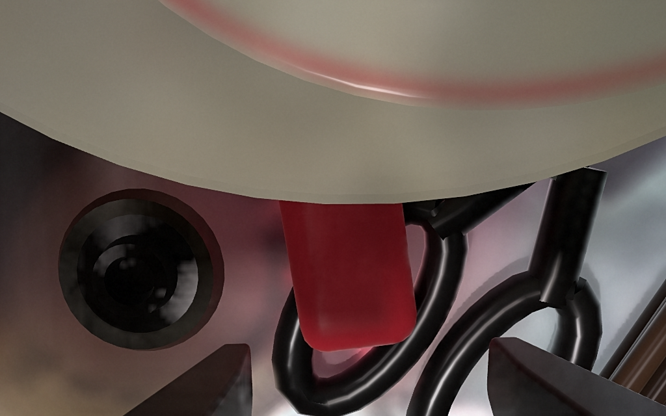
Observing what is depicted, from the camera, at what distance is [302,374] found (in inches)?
6.16

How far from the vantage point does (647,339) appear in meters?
0.15

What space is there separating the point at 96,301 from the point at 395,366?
2.95 inches

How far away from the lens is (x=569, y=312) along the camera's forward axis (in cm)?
15.2

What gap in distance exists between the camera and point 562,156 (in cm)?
9.0

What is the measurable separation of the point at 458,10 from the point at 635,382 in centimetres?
10.1

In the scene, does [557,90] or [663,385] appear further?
[663,385]

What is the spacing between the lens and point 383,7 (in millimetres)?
92

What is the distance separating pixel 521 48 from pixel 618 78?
0.043 feet

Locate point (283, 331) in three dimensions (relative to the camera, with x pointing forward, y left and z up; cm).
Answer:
(15.5, 1.2, -2.9)

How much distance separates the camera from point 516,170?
3.58 inches

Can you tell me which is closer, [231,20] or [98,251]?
[231,20]

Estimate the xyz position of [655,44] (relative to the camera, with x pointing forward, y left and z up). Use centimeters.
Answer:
(8.5, -4.2, 2.1)

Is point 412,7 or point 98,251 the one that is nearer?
point 412,7

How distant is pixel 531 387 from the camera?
87 mm

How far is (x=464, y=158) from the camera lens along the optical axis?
0.09m

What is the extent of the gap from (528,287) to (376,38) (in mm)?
83
